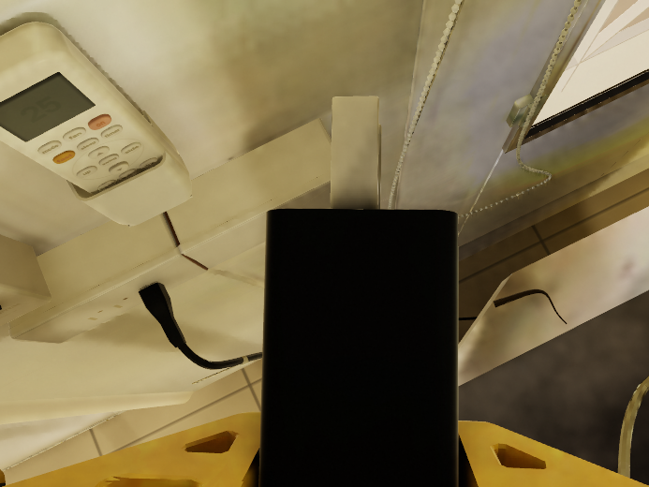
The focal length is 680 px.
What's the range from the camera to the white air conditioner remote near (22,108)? 10.2 inches.
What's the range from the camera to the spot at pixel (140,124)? 12.5 inches.
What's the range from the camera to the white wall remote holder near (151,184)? 14.3 inches.
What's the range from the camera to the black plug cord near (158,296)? 18.6 inches.
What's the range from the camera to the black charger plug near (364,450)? 2.9 inches.
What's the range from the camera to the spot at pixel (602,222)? 66.0 inches.
